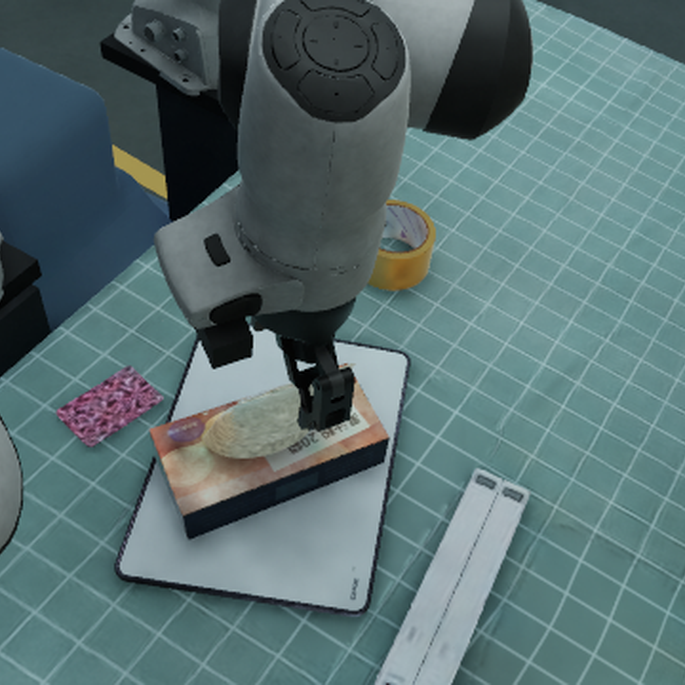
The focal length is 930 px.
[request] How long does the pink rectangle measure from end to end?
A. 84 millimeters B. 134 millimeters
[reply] A. 84 millimeters
